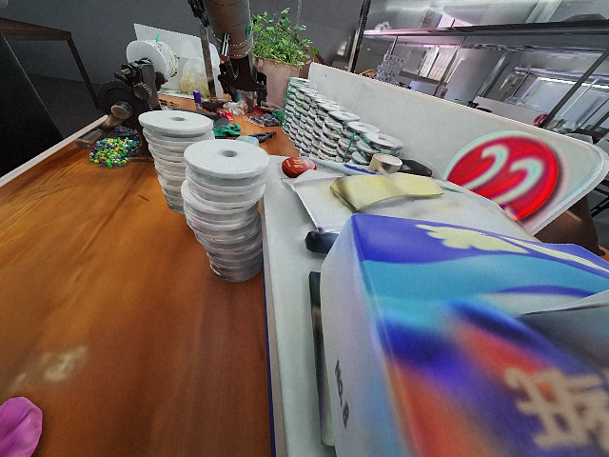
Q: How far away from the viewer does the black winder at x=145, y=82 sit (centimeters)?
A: approx. 34.5 centimeters
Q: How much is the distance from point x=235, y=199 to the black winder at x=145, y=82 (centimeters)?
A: approx. 36.3 centimeters
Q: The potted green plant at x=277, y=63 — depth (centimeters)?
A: approx. 69.9 centimeters
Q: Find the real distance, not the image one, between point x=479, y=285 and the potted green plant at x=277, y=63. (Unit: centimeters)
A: approx. 88.9 centimeters
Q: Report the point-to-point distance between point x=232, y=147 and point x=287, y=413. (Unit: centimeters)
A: approx. 18.9 centimeters
